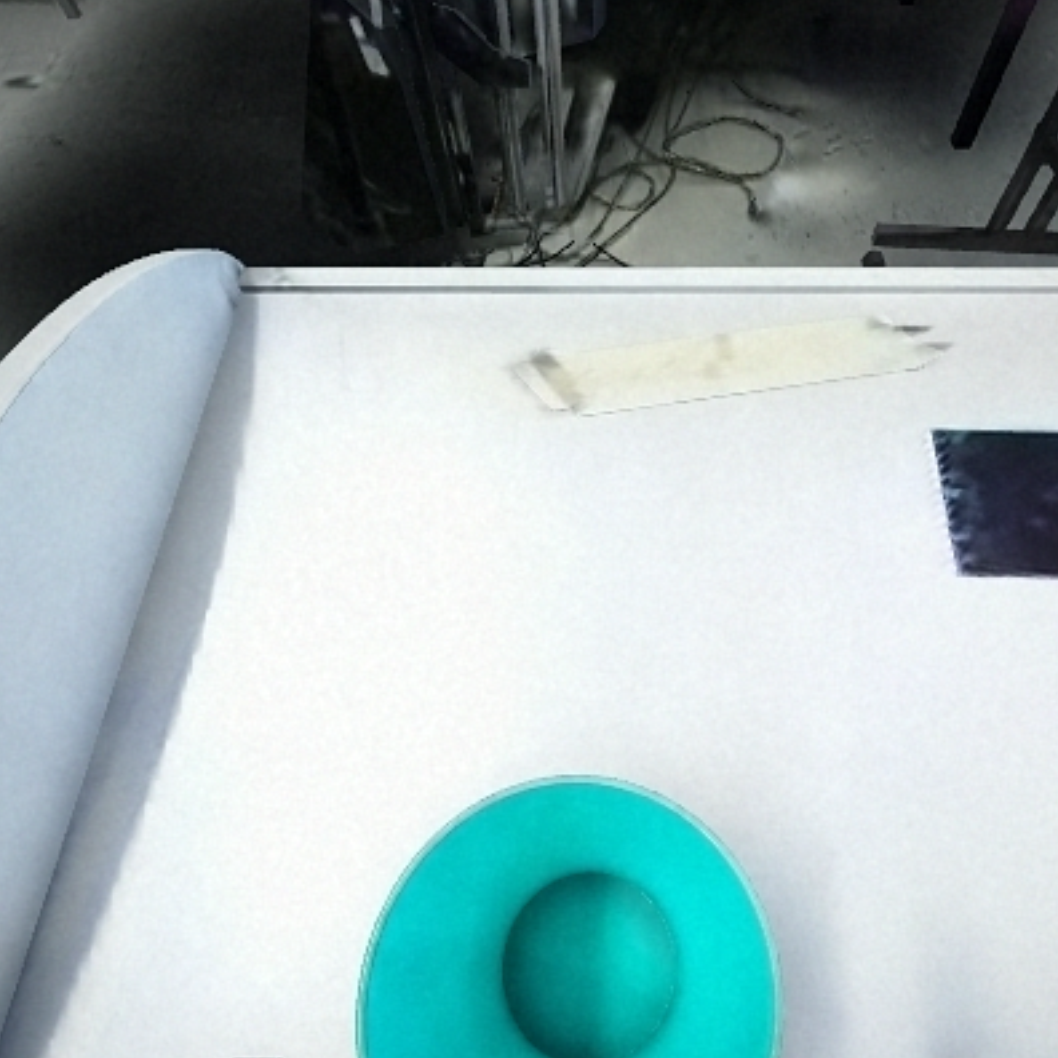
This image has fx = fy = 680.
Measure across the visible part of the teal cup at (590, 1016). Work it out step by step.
True span: about 4.9 cm
Endpoints: (355, 1016), (785, 1016)
Apparent span = 785 - 355 = 430 px
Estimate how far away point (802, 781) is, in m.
0.155
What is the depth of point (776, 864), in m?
0.148
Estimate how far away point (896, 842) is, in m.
0.150
